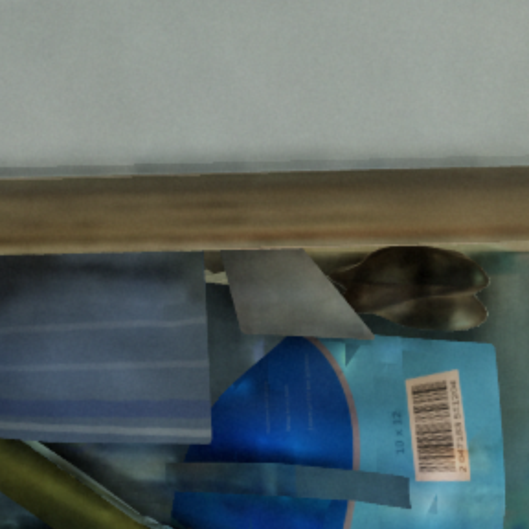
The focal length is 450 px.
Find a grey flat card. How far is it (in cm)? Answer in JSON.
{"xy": [267, 285], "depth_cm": 12.3}
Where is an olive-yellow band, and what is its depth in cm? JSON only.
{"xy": [68, 489], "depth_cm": 14.8}
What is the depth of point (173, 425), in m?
0.115
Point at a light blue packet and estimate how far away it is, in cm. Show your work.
Position in the image: (382, 445)
Edges: (165, 476), (503, 524)
Apparent size = √((503 - 165)² + (524 - 476)²) = 341 px
Actual size ≈ 10.0 cm
Distance = focal length × actual size / apparent size = 450 × 10.0 / 341 = 13.2 cm
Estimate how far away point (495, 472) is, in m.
0.118
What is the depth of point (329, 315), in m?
0.125
